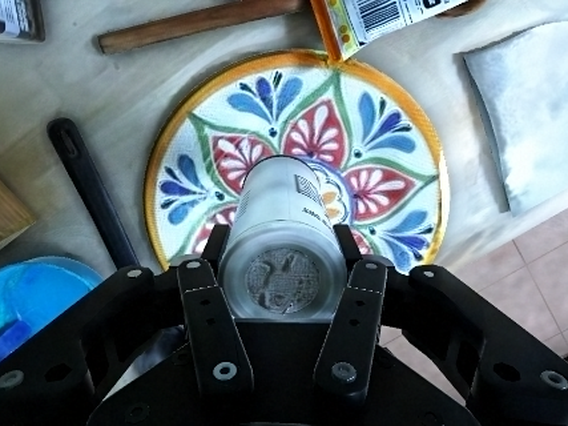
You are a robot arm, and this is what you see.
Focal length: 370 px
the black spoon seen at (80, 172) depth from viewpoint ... 0.315 m.
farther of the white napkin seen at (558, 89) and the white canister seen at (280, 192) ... The white napkin.
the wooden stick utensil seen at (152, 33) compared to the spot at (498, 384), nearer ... The spot at (498, 384).
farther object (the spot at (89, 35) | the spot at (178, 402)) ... The spot at (89, 35).
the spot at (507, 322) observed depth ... 0.103 m.
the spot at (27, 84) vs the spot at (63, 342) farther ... The spot at (27, 84).
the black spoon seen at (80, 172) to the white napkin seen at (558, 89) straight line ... 0.401 m.
